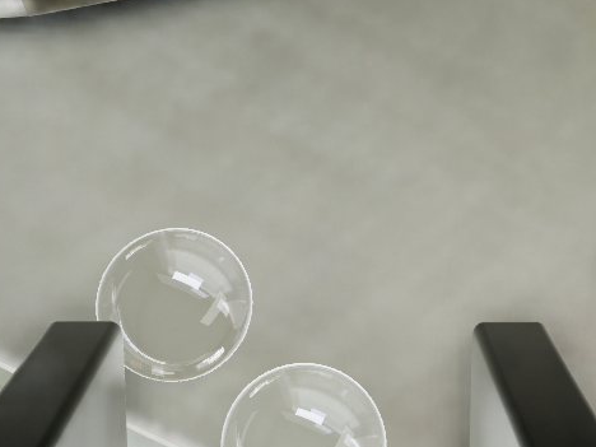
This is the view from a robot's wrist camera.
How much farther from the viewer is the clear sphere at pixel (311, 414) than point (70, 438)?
1.5 in.
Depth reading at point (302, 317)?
5.6 in.
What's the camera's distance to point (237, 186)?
5.8 in.
